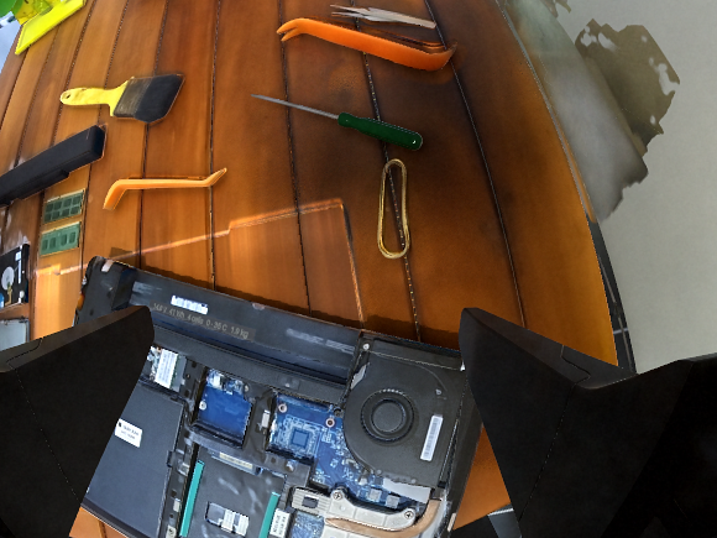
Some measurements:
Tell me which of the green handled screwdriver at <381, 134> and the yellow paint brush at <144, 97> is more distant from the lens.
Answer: yellow paint brush
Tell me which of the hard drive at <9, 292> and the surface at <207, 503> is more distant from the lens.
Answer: hard drive at <9, 292>
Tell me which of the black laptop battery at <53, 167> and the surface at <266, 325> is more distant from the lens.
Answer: black laptop battery at <53, 167>
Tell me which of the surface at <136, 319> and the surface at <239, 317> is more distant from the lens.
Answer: surface at <239, 317>
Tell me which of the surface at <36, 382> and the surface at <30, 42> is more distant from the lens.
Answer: surface at <30, 42>
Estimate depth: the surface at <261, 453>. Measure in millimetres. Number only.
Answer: 268
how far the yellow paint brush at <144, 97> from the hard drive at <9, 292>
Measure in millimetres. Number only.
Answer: 276
